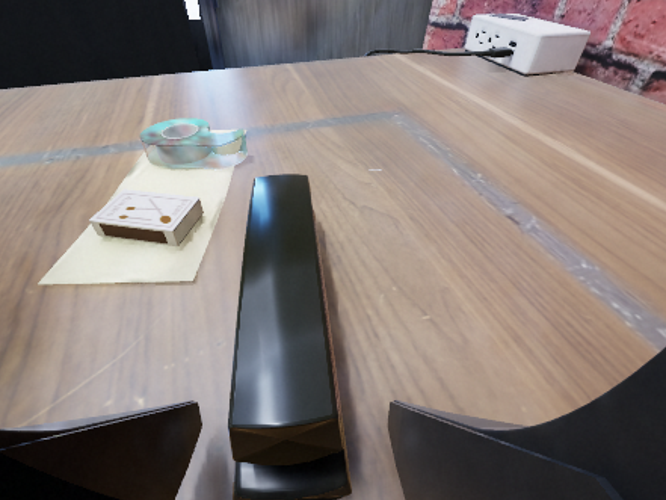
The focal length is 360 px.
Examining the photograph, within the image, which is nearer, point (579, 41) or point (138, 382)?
point (138, 382)

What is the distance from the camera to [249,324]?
0.359 ft

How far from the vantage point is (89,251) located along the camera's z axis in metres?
0.203

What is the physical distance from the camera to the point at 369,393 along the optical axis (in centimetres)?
14.3

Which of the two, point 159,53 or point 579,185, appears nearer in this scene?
point 579,185

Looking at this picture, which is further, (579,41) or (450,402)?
(579,41)

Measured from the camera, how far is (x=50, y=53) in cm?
129.4

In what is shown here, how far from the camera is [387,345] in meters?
0.161

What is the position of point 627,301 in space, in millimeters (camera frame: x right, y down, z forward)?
(145, 26, 183)

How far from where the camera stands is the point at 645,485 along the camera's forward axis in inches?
1.25

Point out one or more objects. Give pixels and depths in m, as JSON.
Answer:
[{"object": "black stapler", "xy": [281, 440], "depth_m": 0.094}, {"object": "green tape dispenser", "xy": [188, 151], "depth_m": 0.266}, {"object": "yellow paper", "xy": [186, 260], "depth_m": 0.198}, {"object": "white power strip box", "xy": [545, 49], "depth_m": 0.437}]

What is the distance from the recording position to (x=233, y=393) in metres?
0.094

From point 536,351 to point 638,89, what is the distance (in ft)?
1.401

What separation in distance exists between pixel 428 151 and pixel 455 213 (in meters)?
0.088

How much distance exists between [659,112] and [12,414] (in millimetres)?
540

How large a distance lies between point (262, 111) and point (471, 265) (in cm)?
27.5

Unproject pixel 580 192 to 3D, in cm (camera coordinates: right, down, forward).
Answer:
(17.1, -3.9, 25.7)

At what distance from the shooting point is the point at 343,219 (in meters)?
0.231
